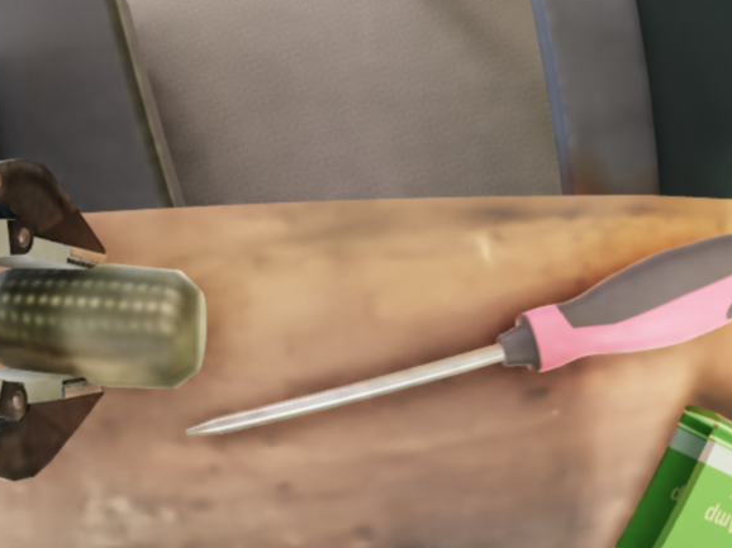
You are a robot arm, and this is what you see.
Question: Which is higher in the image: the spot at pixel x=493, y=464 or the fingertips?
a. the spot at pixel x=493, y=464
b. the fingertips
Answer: b. the fingertips

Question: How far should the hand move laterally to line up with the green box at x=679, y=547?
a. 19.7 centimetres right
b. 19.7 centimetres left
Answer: a. 19.7 centimetres right

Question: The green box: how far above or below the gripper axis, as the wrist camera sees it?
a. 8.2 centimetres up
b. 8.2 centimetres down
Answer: b. 8.2 centimetres down

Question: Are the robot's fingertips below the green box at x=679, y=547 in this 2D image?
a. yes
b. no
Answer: b. no

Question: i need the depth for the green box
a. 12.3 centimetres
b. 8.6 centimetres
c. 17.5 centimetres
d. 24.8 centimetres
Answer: c. 17.5 centimetres

